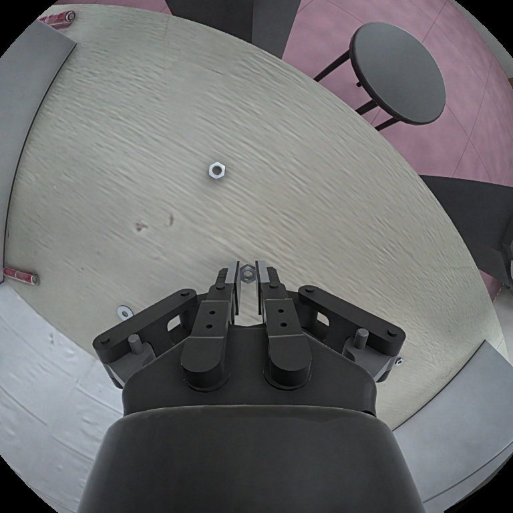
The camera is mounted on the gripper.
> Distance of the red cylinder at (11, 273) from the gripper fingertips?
About 13.1 in straight-line.
